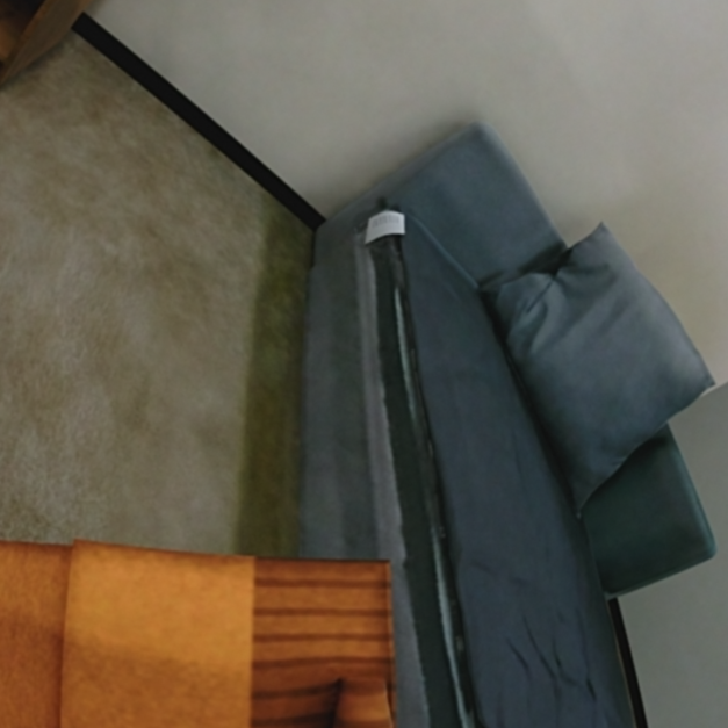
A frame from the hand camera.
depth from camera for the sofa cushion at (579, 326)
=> 120.2 cm
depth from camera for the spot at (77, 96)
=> 91.3 cm
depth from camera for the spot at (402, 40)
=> 111.9 cm
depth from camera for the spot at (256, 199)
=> 133.1 cm
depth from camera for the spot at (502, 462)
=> 92.1 cm
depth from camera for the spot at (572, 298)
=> 123.2 cm
